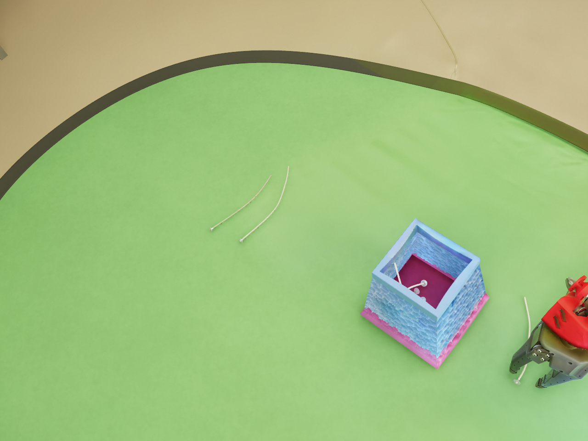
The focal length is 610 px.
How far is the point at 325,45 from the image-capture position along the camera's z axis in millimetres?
2106

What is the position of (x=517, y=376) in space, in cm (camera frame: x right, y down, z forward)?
(29.1, 20.3, 79.9)

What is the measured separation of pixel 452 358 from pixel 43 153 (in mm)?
766

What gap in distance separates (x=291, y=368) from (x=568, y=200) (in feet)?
1.536

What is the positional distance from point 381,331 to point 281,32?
1.551 m

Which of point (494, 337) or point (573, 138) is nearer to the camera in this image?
point (494, 337)

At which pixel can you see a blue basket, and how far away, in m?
(415, 247), 0.836 m

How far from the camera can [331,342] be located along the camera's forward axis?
0.854m

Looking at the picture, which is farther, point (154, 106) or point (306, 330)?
point (154, 106)

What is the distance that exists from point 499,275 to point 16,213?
778 millimetres

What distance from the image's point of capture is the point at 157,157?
1046 mm

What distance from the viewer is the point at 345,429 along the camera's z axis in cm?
79.7

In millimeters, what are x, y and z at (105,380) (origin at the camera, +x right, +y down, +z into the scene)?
(-268, 227, 873)

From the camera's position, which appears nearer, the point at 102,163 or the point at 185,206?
the point at 185,206

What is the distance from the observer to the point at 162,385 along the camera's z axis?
858mm

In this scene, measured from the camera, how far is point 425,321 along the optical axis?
2.406 feet

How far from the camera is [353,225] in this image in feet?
3.066

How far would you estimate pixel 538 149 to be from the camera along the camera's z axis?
94.7cm
